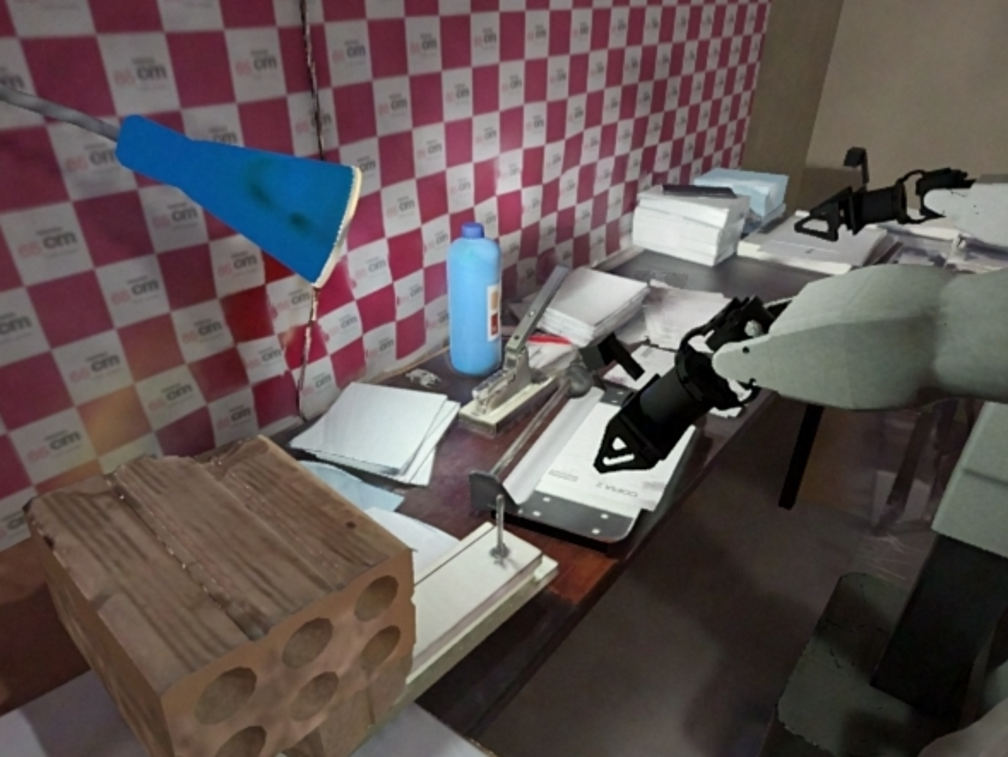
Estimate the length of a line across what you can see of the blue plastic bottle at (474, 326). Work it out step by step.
Actual size ~ 20.0 cm
Edges: (474, 239), (474, 375)
Size in the image = 375 - 239 = 136 px
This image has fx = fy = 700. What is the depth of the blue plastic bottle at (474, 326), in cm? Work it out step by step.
Distance = focal length * actual size / size in the image = 700 * 20.0 / 136 = 102.9 cm
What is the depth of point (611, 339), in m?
0.707
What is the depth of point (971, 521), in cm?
103.2
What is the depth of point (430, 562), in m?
0.641
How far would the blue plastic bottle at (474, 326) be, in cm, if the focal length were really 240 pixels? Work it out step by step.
Distance = focal length * actual size / size in the image = 240 * 20.0 / 136 = 35.3 cm
